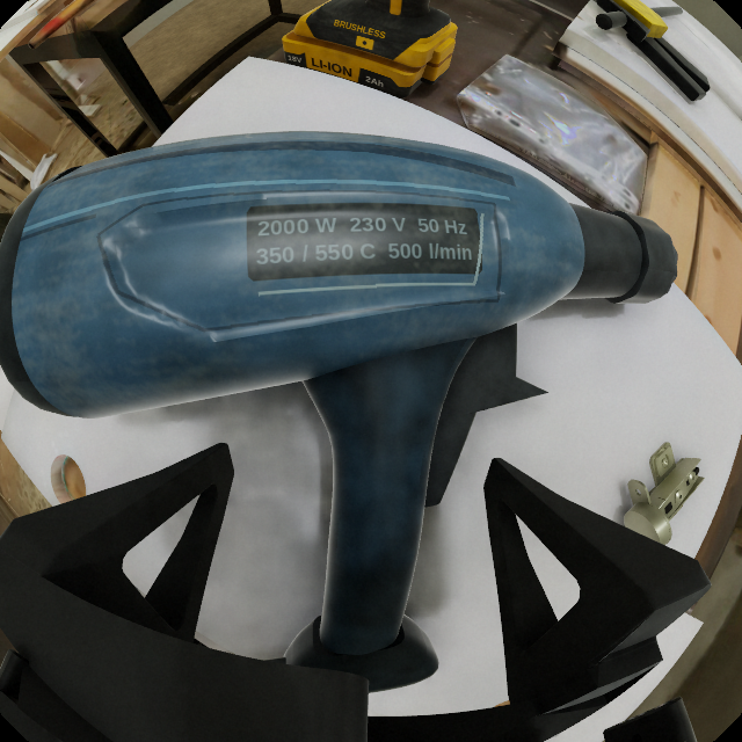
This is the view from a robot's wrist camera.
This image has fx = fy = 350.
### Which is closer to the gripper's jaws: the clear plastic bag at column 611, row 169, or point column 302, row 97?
Closer one's point column 302, row 97.

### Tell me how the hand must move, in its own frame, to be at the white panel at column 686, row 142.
Shift 28.8 centimetres right, 19.0 centimetres up and 16.6 centimetres forward.

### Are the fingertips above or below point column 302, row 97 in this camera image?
In the camera image, the fingertips are below point column 302, row 97.

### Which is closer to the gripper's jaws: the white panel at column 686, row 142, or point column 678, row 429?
Closer one's point column 678, row 429.

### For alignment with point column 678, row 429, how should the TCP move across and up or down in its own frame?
To line the gripper up with point column 678, row 429 in its own frame, it should move 20.0 centimetres right and 2.6 centimetres down.

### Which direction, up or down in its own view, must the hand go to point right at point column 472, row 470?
Nudge it down.

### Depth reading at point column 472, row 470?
The camera is 15.4 centimetres from point column 472, row 470.

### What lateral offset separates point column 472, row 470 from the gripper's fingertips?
Roughly 5.1 centimetres right.

